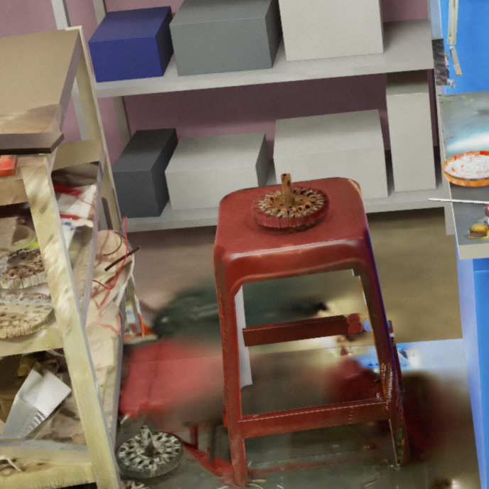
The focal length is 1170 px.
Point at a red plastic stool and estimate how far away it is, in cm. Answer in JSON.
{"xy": [255, 253], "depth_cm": 225.7}
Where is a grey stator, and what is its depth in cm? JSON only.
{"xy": [155, 453], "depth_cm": 250.0}
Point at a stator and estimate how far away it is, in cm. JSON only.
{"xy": [283, 215], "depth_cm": 230.4}
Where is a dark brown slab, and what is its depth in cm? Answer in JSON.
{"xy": [41, 139], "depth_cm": 203.2}
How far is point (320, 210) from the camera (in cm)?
230.7
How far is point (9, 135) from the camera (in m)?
2.066
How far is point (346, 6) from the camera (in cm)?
320.6
